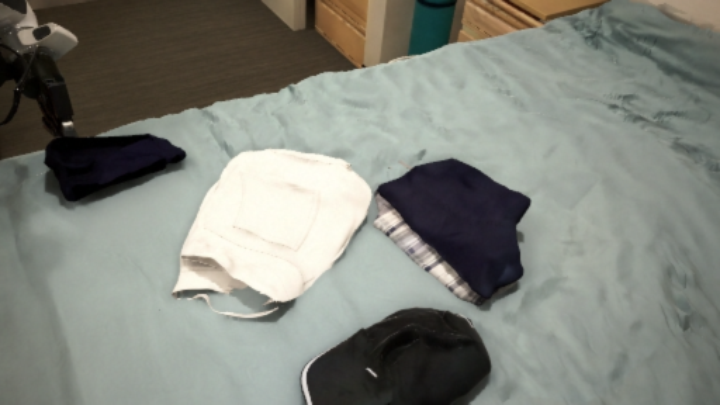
For this image, determine the depth of the dark navy garment located at (135, 155). In cm, please.

101.1 centimeters

Give me the depth of the spot at (580, 103). In cm, please.

129.9 centimeters

The spot at (253, 141) and the spot at (494, 311): which is further from the camera?

the spot at (253, 141)

What depth does the camera see the spot at (281, 113) at (cm)?

117.3 centimeters

how far apart the dark navy garment located at (135, 155) and the spot at (580, 103)
In cm, please.

97.0 centimeters

is the spot at (693, 183) behind the spot at (618, 44) depth-wise

no

